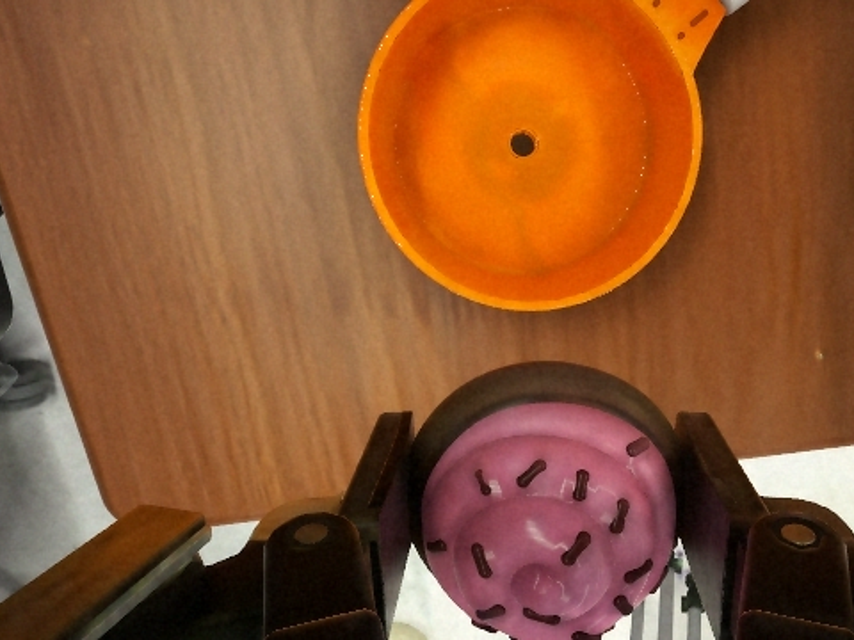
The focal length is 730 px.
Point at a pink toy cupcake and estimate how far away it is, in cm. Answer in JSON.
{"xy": [559, 536], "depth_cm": 10.7}
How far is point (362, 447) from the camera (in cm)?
24.4
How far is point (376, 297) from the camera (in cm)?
22.9
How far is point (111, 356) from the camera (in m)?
0.232
